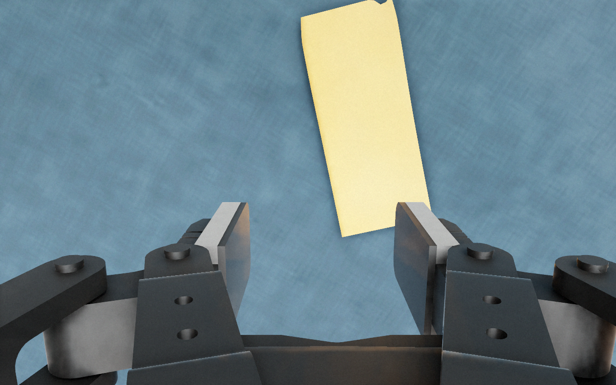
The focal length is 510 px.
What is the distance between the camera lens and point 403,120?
0.760 feet

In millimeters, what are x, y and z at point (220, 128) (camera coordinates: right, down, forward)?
(-41, -30, 238)

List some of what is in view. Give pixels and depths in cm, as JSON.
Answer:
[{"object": "yellow strip", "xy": [351, 48], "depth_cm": 22.6}]

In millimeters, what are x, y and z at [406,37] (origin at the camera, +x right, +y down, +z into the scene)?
(44, -70, 227)

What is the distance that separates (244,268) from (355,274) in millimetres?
126

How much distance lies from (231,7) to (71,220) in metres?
0.129

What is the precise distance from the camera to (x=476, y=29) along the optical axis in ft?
0.740

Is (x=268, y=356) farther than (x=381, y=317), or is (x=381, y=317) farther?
(x=381, y=317)

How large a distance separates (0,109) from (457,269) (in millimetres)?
235

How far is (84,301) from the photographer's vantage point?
0.087 metres

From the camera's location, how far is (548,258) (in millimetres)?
245

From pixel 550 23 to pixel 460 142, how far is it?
0.211ft

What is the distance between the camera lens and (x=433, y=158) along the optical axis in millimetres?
237

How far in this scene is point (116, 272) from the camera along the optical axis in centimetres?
25.4

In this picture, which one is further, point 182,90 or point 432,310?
point 182,90

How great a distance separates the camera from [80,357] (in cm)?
9.0

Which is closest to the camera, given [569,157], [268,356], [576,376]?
[268,356]

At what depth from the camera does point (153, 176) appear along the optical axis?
9.61 inches
